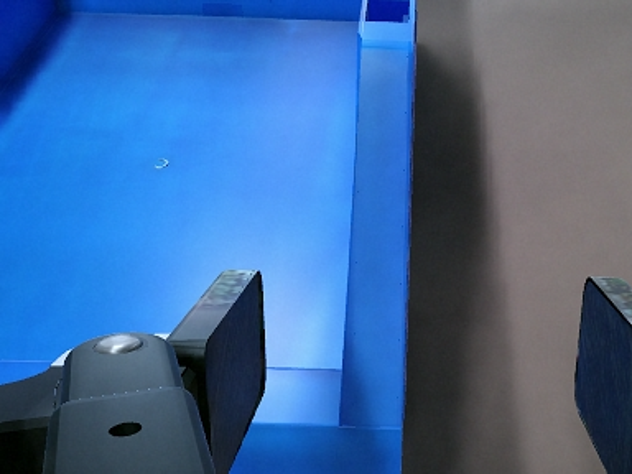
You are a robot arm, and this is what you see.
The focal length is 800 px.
lateral and vertical TCP move to pixel x=377, y=458: 0.9 centimetres left / 5.1 centimetres down
lateral and vertical TCP move to pixel x=171, y=30: 15.2 centimetres left / 5.5 centimetres up
remaining stroke from the jaw tips to pixel x=171, y=30: 37.9 centimetres
distance from camera to pixel x=377, y=458: 19.4 centimetres
